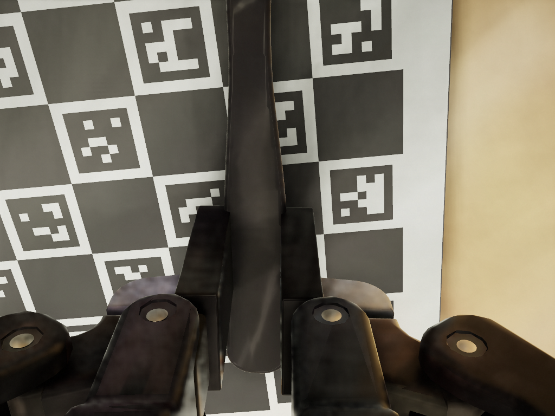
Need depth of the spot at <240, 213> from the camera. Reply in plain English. It's about 12.1 cm away.
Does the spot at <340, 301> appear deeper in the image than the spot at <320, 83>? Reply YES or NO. NO.
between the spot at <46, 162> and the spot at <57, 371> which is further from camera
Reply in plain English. The spot at <46, 162> is the farther one.
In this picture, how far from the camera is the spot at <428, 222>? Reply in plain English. Approximately 13.8 cm.
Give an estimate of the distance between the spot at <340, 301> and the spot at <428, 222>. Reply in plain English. About 6.1 cm, straight-line.
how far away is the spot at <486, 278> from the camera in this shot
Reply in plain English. 15.5 cm or so.
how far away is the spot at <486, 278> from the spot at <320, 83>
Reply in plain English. Somewhere around 7.6 cm.
